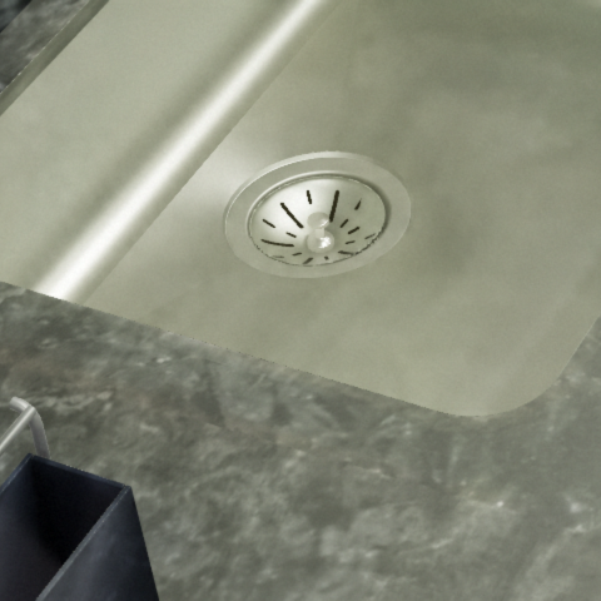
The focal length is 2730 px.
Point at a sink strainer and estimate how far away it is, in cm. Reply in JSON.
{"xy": [306, 212], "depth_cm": 171.0}
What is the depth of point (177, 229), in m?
1.677
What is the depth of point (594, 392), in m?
1.318
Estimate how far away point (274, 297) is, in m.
1.626
